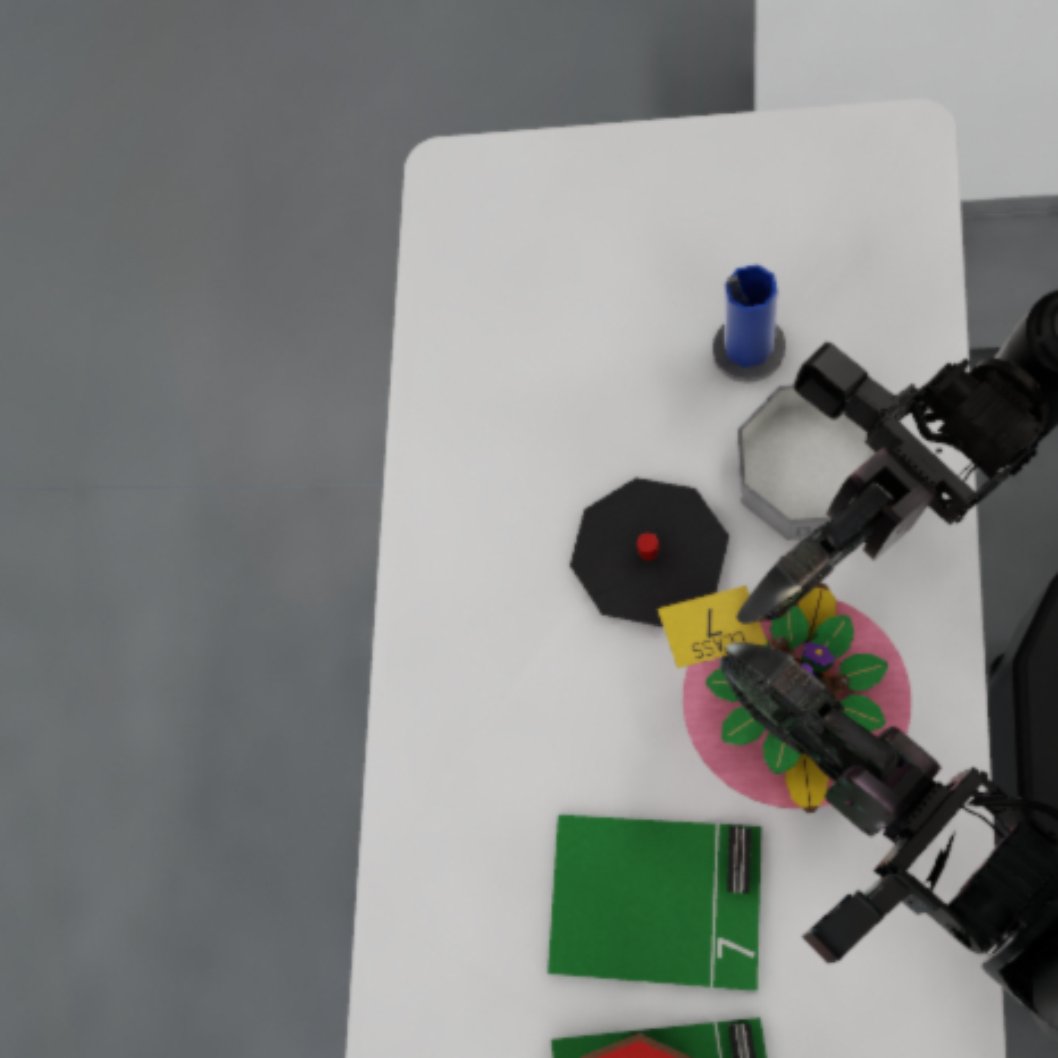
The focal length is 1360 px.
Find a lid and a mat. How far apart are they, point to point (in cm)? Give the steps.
Lid: pixel (652, 541), depth ≈ 135.2 cm
Mat: pixel (691, 902), depth ≈ 128.1 cm
Difference across the image ≈ 34.7 cm
Depth difference = 135.2 - 128.1 = 7.1 cm
Total distance = sqrt(difference across the image^2 + depth difference^2) = sqrt(34.7^2 + 7.1^2) = 35.4 cm
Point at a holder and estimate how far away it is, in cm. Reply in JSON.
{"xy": [736, 359], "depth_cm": 140.2}
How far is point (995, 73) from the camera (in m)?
1.82
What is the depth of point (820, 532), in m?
1.05
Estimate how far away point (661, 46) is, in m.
2.45
